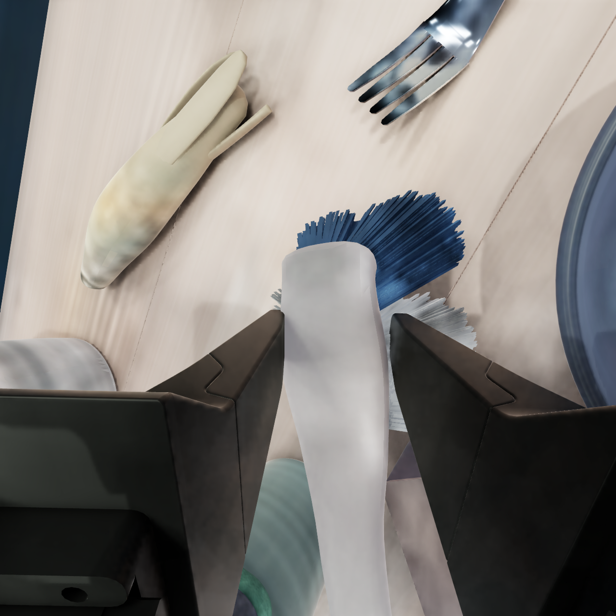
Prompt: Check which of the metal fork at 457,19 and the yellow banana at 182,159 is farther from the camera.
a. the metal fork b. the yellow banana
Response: b. the yellow banana

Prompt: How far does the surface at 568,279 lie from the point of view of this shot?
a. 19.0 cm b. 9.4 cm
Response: b. 9.4 cm

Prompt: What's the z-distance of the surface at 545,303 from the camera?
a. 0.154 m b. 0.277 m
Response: a. 0.154 m

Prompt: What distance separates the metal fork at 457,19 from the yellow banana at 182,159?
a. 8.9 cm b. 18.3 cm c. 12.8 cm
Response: c. 12.8 cm

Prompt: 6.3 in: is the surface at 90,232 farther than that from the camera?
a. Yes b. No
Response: a. Yes

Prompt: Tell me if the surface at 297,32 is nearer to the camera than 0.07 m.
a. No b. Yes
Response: a. No

